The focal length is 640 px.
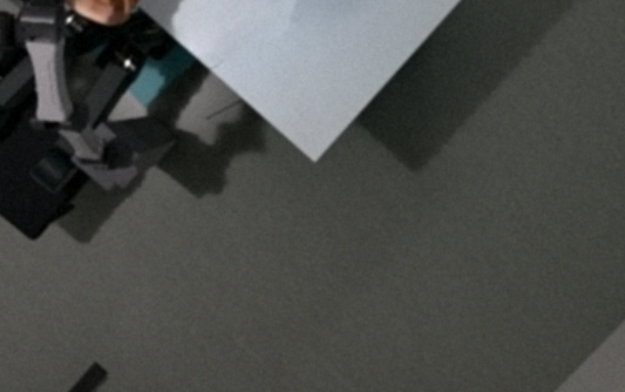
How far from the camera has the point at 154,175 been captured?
8.199 ft

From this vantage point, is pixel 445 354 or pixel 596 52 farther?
pixel 445 354

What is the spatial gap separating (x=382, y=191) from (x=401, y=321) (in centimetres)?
53.3

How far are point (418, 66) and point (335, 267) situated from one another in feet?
2.795

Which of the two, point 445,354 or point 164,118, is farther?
point 445,354

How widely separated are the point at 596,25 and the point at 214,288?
1.800 meters

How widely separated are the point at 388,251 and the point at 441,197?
299 millimetres

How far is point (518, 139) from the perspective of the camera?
2538mm

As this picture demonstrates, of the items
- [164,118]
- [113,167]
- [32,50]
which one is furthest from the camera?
[164,118]

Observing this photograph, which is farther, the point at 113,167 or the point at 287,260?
the point at 287,260

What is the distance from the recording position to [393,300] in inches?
103.09

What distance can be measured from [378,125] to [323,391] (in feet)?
3.615

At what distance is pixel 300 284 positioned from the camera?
259.2cm

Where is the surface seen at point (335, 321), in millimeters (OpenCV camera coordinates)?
(91, 503, 2622)

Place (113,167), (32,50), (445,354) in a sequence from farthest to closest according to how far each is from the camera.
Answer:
(445,354) → (113,167) → (32,50)

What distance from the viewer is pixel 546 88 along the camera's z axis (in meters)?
2.512

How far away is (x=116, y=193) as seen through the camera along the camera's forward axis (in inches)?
98.56

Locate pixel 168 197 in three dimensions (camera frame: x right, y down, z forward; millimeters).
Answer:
(-573, 6, 2515)

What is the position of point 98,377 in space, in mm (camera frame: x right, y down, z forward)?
(-867, 732, 2581)

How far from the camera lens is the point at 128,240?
99.79 inches

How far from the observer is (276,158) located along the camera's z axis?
2.509 m

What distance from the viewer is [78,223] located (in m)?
2.516

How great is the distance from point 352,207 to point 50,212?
3.700 feet
